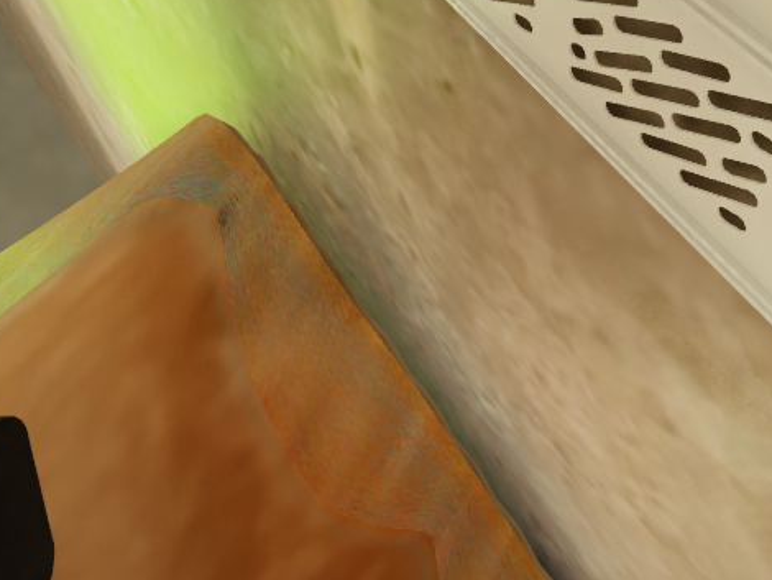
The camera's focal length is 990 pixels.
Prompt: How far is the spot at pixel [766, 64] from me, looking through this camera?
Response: 25.0 cm

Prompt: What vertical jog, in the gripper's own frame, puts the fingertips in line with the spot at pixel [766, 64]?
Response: Down: 1.8 cm

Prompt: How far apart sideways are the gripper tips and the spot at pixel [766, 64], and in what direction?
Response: Right: 6.2 cm

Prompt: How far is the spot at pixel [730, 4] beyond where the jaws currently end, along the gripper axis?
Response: 19.4 cm

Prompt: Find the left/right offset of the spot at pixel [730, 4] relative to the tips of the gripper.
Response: Right: 5.4 cm

